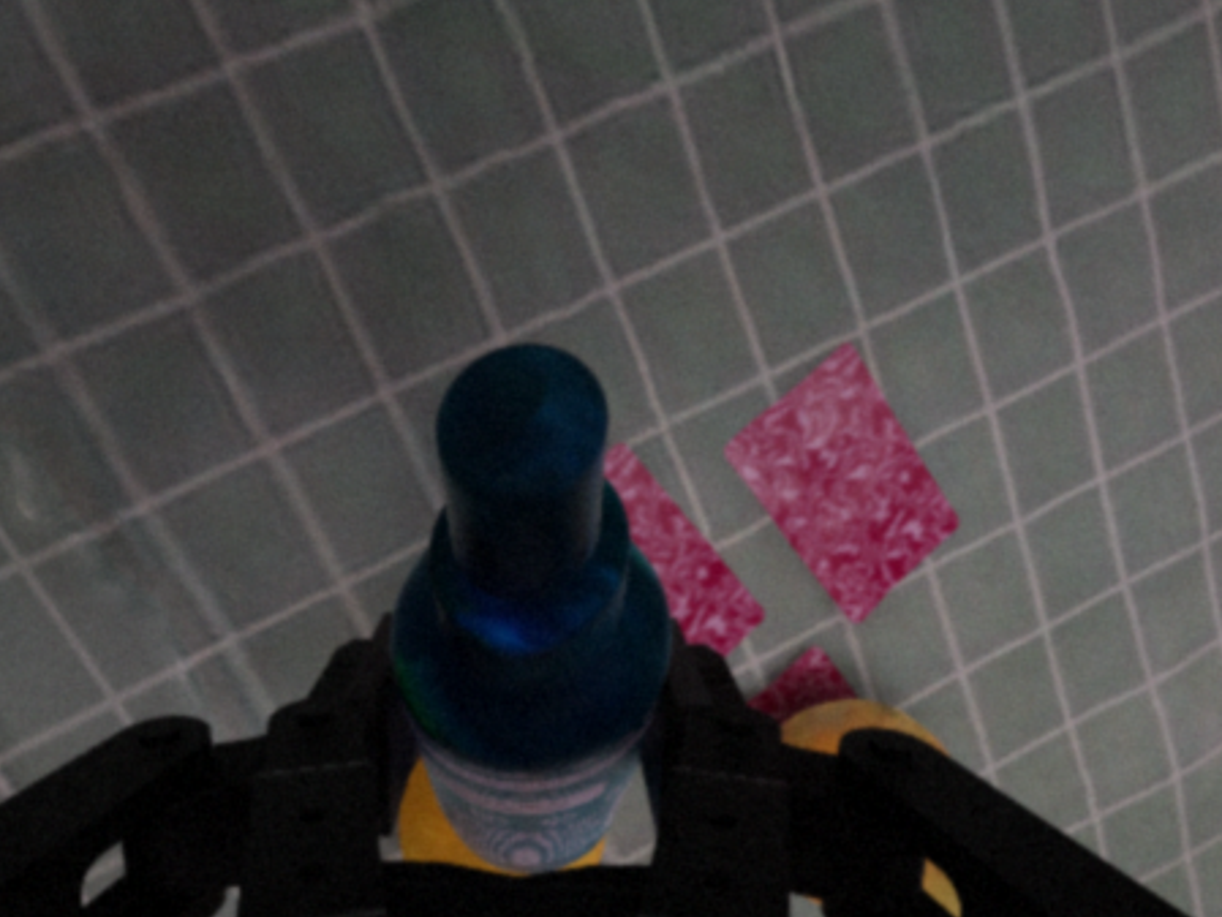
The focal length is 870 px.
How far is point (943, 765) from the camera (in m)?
0.10
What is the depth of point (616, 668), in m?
0.12
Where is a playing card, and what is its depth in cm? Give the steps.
Location: (845, 510)
Endpoints: (783, 533), (908, 440)
Size in pixels = sqrt((908 - 783)^2 + (533 - 440)^2) = 156 px
Real size: about 5.6 cm
Distance from the camera = focal length * real size / size in pixels = 870 * 5.6 / 156 = 31.2 cm
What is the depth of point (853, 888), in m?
0.11
